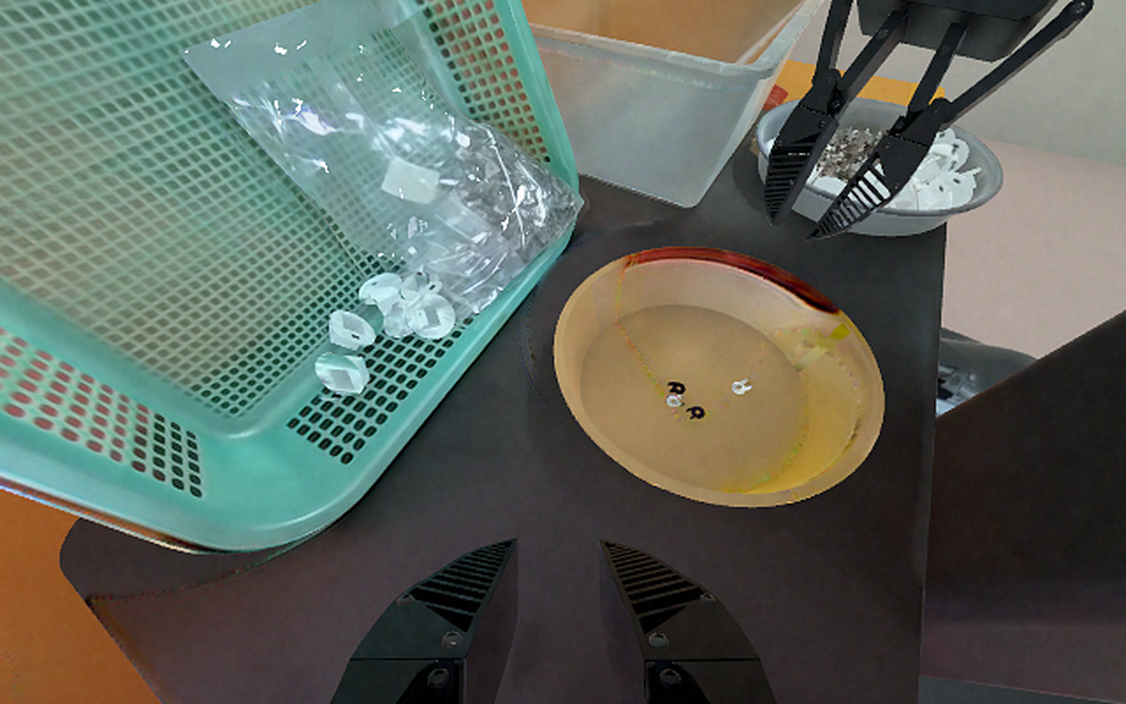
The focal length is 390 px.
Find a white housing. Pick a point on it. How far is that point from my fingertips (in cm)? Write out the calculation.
Where the fingertips would meet: at (558, 579), depth ≈ 13.3 cm
White housing: at (424, 321), depth ≈ 32.2 cm
Forward = object depth − fingertip depth = 32.2 − 13.3 = 18.9 cm
Right of the fingertips ≈ -11.2 cm
Down from the fingertips ≈ -10.3 cm
Total distance = √(forward² + right² + down²) = √(18.9² + (-11.2)² + (-10.3)²) = 24.3 cm
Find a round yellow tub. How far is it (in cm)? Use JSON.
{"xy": [607, 379], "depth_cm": 30.2}
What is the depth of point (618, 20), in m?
0.55
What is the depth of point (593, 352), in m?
0.32
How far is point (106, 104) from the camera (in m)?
0.21
